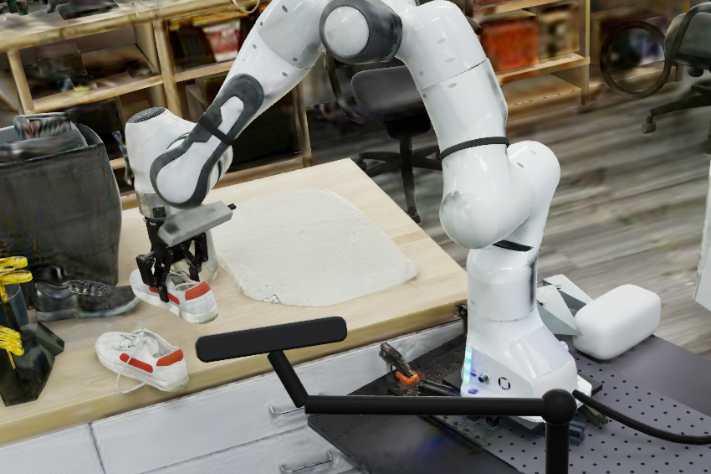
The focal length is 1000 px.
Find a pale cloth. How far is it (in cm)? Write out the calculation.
Pixel: (296, 260)
Edge pixels: (224, 269), (382, 229)
Size in the image = sqrt((382 - 224)^2 + (269 - 229)^2) = 163 px
Actual size ≈ 36.9 cm
Distance from the camera = focal length * actual size / size in the image = 1000 * 36.9 / 163 = 226.4 cm
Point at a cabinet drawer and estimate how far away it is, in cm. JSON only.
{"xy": [150, 432], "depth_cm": 187.7}
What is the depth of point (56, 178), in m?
2.044
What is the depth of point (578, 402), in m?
1.602
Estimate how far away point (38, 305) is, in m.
2.051
